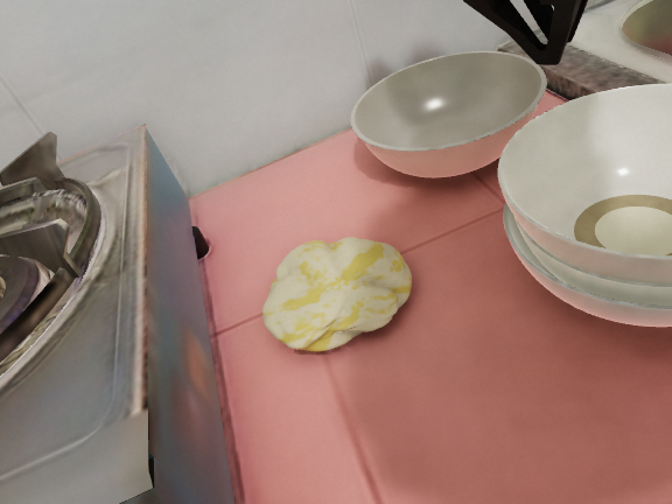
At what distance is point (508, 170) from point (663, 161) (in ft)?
0.299

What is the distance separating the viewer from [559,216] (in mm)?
282

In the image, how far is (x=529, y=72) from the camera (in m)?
0.404

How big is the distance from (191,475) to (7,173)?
250 millimetres

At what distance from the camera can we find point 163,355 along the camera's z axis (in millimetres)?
230

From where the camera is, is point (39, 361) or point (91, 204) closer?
point (39, 361)

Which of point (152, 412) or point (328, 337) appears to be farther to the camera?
point (328, 337)

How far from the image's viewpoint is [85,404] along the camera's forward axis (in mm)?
204

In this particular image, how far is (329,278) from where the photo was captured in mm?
318

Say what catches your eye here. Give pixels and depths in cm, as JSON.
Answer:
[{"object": "white bowl", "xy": [632, 152], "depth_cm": 28.7}, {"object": "yellowish white dish cloth", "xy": [298, 310], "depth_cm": 31.0}]

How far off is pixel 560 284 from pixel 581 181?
8.8cm

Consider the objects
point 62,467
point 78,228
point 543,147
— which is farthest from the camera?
point 78,228

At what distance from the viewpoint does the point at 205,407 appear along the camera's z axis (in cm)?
25.6

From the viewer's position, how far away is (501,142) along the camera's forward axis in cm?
36.0

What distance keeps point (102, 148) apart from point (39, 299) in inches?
7.96

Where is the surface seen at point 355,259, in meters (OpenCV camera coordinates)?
(0.012, 0.005, 0.325)

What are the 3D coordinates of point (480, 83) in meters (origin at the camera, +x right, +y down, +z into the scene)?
(0.130, -0.153, 0.451)

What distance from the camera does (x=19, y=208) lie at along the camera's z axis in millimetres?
377
